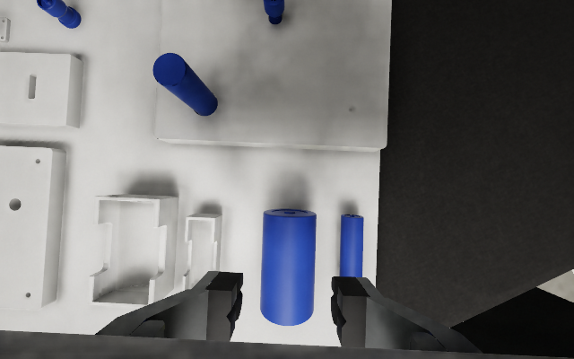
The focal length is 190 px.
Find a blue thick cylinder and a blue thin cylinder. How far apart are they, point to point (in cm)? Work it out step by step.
Blue thick cylinder: pixel (290, 293), depth ≈ 10.0 cm
Blue thin cylinder: pixel (352, 223), depth ≈ 11.9 cm
Gap in the image plane ≈ 5.2 cm
Depth gap = 11.9 - 10.0 = 1.9 cm
Total distance = √(gap in the image plane² + depth gap²) = √(5.2² + 1.9²) = 5.5 cm
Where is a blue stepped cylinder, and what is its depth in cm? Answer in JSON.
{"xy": [73, 16], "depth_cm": 13.5}
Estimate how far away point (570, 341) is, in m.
0.207
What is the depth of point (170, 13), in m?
0.124
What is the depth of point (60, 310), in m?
0.134
